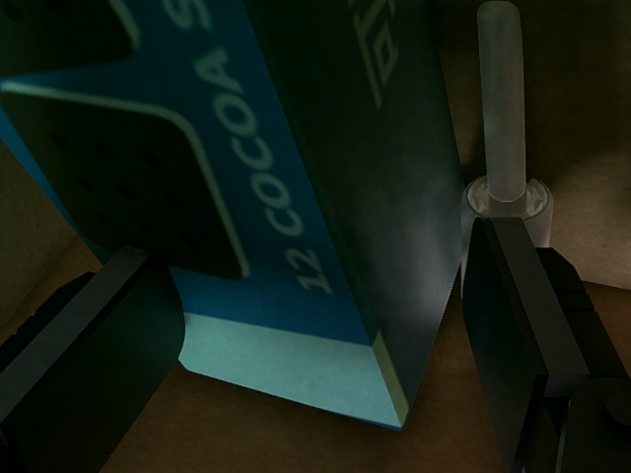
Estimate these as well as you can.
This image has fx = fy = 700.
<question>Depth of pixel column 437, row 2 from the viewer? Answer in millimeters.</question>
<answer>It's about 108 millimeters away.</answer>
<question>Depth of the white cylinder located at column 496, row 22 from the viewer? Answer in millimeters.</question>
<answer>It's about 104 millimeters away.</answer>
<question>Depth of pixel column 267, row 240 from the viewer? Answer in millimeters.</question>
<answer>It's about 92 millimeters away.</answer>
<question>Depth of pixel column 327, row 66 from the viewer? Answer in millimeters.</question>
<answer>It's about 80 millimeters away.</answer>
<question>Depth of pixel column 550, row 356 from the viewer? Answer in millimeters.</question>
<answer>It's about 88 millimeters away.</answer>
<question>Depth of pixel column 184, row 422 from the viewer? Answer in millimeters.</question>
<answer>It's about 140 millimeters away.</answer>
